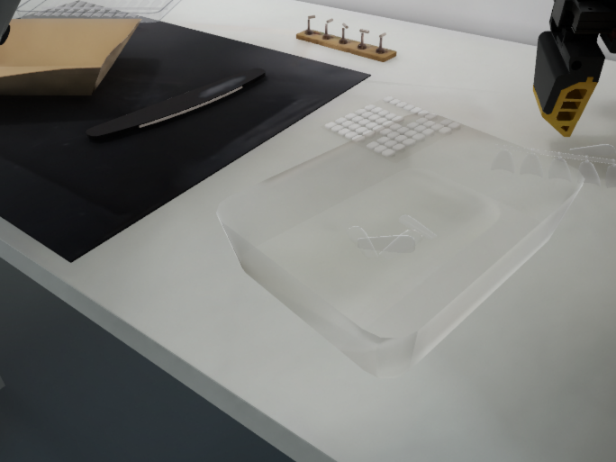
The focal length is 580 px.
Find the distance between the clear plastic container at (506, 211) and the camera.
Somewhere near 14.2 inches.
Need to know if pixel (338, 130) is further from the camera than the wooden strip at (322, 39). True or false?
false
Which is at a greater distance from the camera, pixel (583, 70) or pixel (30, 122)?
Probably pixel (30, 122).
